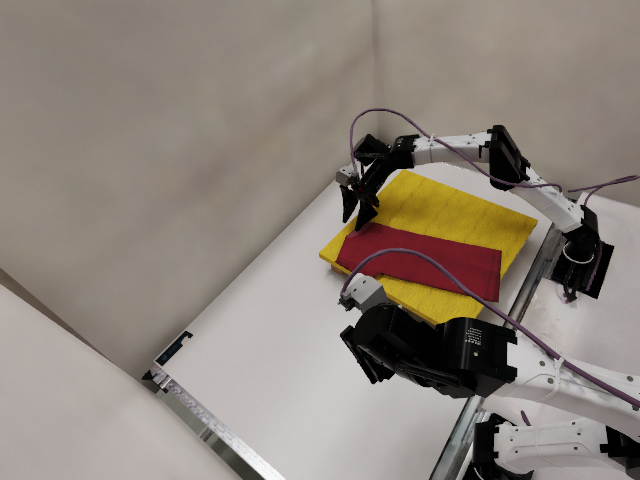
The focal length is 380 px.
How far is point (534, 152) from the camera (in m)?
1.23
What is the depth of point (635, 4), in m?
0.86
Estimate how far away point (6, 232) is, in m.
0.64
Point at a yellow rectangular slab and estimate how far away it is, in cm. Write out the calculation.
Pixel: (413, 205)
Endpoints: (384, 188), (519, 250)
Span in the image = √((519 − 384)² + (250 − 188)²) = 149 px
True span ≈ 42.6 cm
Depth = focal length × true span ÷ span in the image = 380 × 42.6 ÷ 149 = 108.6 cm
